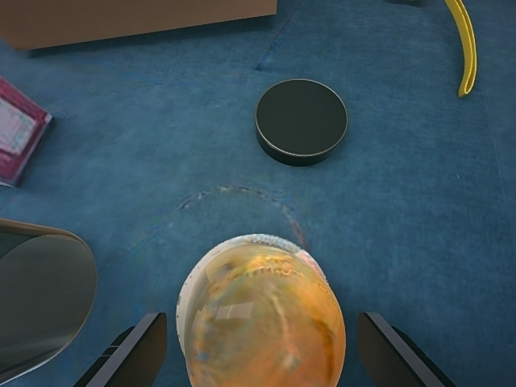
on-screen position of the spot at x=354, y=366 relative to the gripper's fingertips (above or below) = below
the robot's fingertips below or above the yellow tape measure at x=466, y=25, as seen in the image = below
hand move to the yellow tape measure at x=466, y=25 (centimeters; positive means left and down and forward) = (-17.0, -19.5, 8.8)
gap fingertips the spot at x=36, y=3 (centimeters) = 26.5
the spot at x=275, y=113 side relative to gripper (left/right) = right
